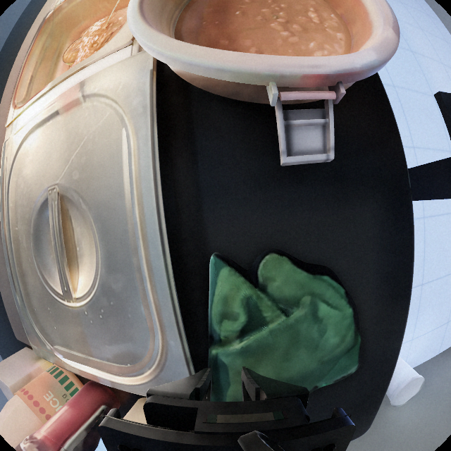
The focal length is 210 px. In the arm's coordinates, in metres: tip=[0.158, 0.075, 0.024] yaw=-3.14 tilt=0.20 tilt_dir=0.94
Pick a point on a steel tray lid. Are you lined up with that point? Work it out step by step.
Steel tray lid: at (87, 309)
Going straight down, the gripper lands at: (229, 356)
Gap right in the picture ~ -0.142 m
Gap up in the picture ~ 0.032 m
Picture right, in the arm's axes = (cos(yaw), sin(yaw)) = (cos(-3.14), sin(-3.14)) = (-1.000, -0.002)
Picture up, in the arm's axes = (-sin(yaw), cos(yaw)) = (0.002, -1.000)
Move = gap right * picture right + gap up * picture up = -0.142 * (-1.000, -0.002) + 0.032 * (0.002, -1.000) = (0.142, -0.032) m
Goal = tip + move = (0.158, 0.075) + (0.142, -0.032) = (0.300, 0.043) m
Length of the move = sqrt(0.142**2 + (-0.032)**2) = 0.146 m
Lined up (within 0.02 m)? 0.146 >= 0.02, so no
